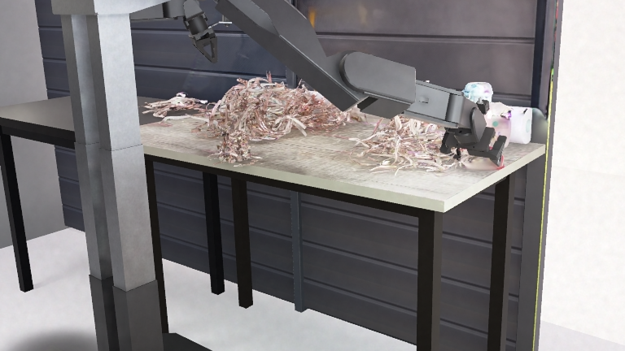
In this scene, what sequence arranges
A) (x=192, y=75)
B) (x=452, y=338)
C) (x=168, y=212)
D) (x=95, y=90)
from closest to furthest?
(x=95, y=90) → (x=452, y=338) → (x=192, y=75) → (x=168, y=212)

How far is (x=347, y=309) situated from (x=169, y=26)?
1325 millimetres

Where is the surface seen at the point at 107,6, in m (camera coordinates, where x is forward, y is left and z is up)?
(1.264, 0.388, 0.319)

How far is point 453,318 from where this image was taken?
2.182m

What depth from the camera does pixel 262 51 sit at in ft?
7.961

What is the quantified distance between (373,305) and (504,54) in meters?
1.005

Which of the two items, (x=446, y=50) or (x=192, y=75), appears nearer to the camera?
(x=446, y=50)

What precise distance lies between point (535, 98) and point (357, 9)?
643 millimetres

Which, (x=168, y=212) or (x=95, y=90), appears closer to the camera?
(x=95, y=90)

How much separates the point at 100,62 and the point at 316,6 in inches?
42.85

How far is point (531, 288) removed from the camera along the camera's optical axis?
1962 millimetres

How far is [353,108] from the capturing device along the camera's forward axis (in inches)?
83.73

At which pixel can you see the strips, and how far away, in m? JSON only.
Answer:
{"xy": [176, 101], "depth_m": 2.525}

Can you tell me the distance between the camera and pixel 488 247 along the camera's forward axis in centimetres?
204.4

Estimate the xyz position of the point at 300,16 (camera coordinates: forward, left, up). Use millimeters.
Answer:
(1278, 23, 304)

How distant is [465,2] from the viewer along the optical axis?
1.911 meters

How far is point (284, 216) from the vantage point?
2.550 m

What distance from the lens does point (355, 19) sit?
2.151 m
